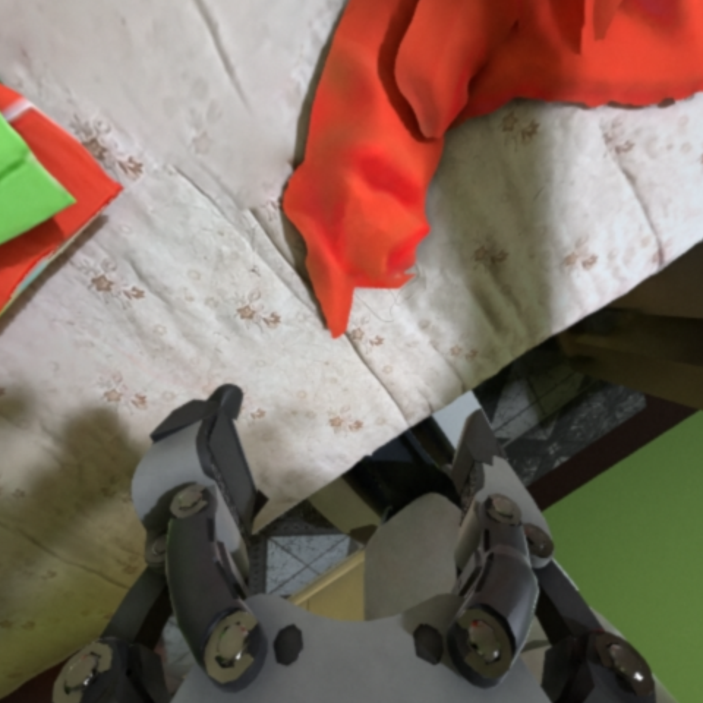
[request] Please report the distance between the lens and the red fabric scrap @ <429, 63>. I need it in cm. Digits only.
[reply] 22.9
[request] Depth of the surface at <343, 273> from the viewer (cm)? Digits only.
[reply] 28.1
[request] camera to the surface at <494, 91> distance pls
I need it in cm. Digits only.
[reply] 27.0
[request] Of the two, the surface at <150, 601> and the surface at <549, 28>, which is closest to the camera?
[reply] surface at <150, 601>
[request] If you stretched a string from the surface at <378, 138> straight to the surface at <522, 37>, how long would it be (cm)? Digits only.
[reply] 15.7
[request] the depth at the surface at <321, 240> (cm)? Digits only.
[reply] 26.0
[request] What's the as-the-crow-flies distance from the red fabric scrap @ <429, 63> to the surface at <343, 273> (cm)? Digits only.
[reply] 15.1
